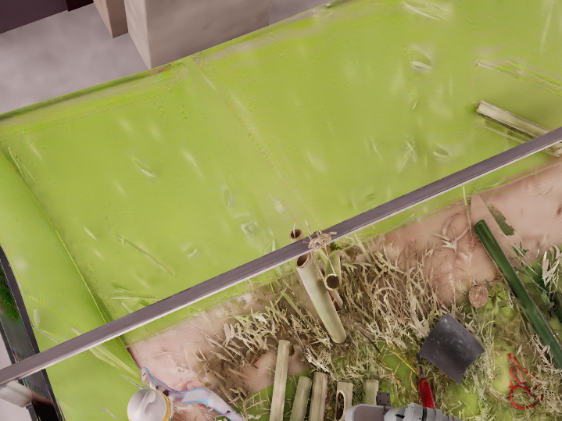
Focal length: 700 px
The z-distance from the camera to the dark grey sheet at 452,357 is 5.3 feet.
Looking through the camera, point 497,209 is about 5.8 feet away.
In this photo, of point 13,174 and point 14,98, the more distant one is point 14,98.
In this image, the depth of point 443,115 is roughly 6.1 feet.
Point 414,173 has a depth from the camera of 5.8 feet.
